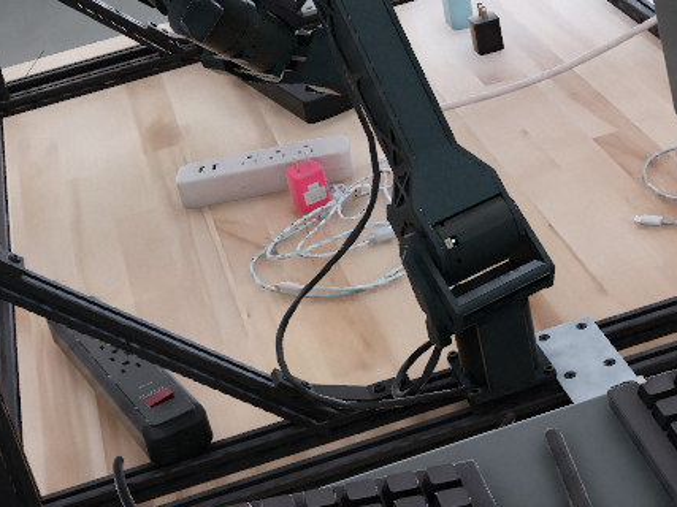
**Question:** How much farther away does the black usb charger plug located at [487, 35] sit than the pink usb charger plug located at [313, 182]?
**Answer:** about 0.25 m

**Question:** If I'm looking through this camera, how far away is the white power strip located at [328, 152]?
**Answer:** about 1.46 m

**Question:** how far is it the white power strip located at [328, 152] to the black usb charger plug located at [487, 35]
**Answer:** about 0.31 m

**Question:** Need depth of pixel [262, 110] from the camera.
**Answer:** about 1.67 m

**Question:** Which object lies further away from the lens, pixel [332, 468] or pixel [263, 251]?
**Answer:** pixel [263, 251]

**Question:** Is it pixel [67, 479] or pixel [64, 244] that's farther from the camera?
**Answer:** pixel [64, 244]

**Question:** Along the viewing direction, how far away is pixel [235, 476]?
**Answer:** about 1.08 m

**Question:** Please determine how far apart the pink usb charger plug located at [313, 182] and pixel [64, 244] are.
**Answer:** about 0.26 m

